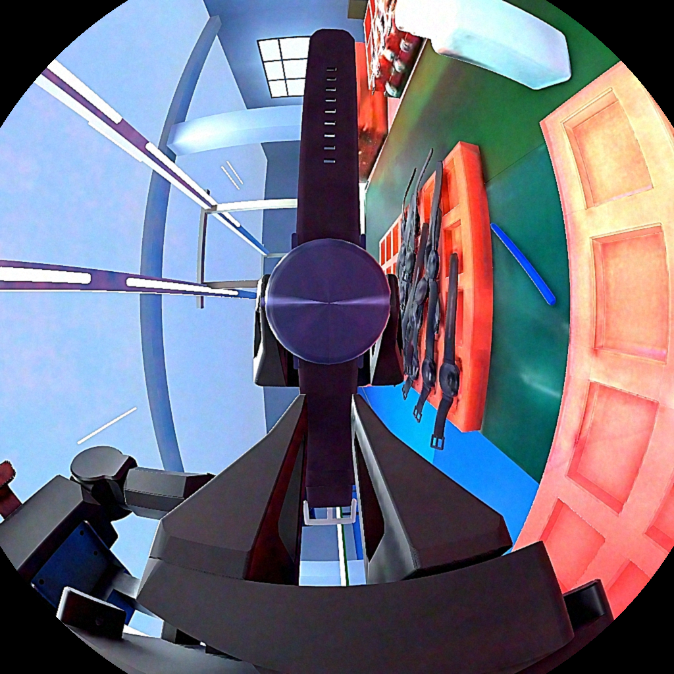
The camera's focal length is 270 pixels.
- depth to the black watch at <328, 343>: 98 mm
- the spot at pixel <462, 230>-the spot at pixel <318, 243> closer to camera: the spot at pixel <318, 243>
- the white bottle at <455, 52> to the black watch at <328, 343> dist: 233 mm
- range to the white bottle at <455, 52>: 110 mm
